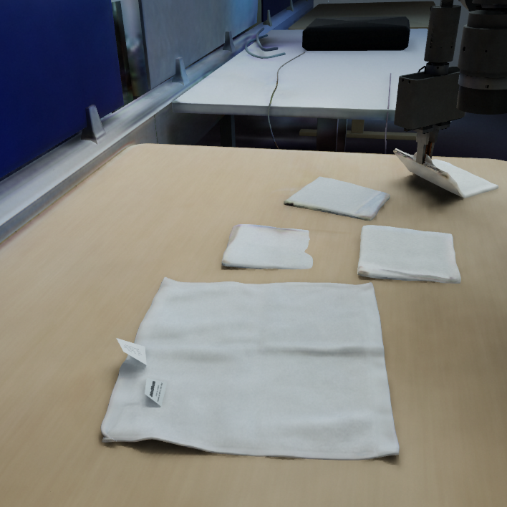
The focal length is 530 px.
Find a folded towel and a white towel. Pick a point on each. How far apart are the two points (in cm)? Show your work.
Folded towel: pixel (447, 180), depth ~ 94.9 cm
White towel: pixel (246, 376), depth ~ 60.5 cm
Difference across the image ~ 46.9 cm
Depth difference = 94.9 - 60.5 = 34.4 cm
Straight-line distance = sqrt(difference across the image**2 + depth difference**2) = sqrt(46.9**2 + 34.4**2) = 58.2 cm
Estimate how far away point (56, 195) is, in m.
1.086
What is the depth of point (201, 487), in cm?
48.6
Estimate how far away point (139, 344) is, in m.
0.662
